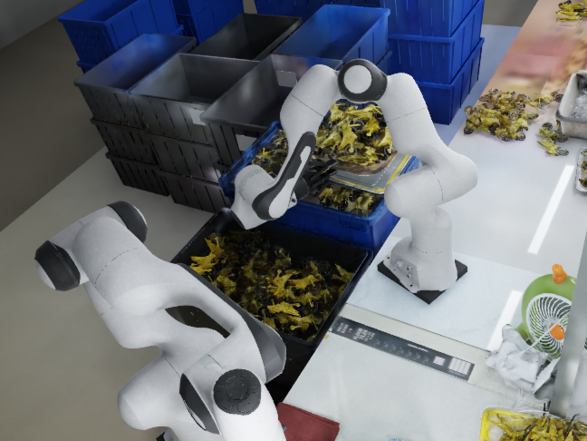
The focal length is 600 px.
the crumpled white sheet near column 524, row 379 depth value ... 1.4 m
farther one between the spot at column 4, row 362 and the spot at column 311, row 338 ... the spot at column 4, row 362
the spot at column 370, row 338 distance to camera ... 1.7 m
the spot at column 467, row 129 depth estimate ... 2.3 m
